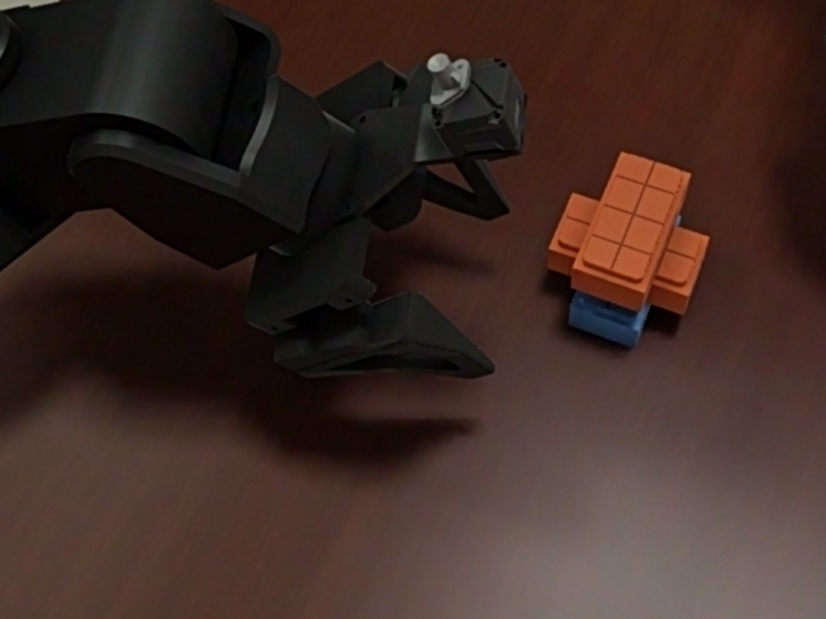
[request] Longest side of the orange long brick at (602, 261) — how long in centimetres? Number only.
[reply] 6.5
[request] How wide is the orange long brick at (602, 261) where the fingers would close on it in centimetres? Number only.
[reply] 3.3
[request] I'd like the distance from the camera to the orange long brick at (602, 261). Measure in centimetres. Number only.
[reply] 51.4
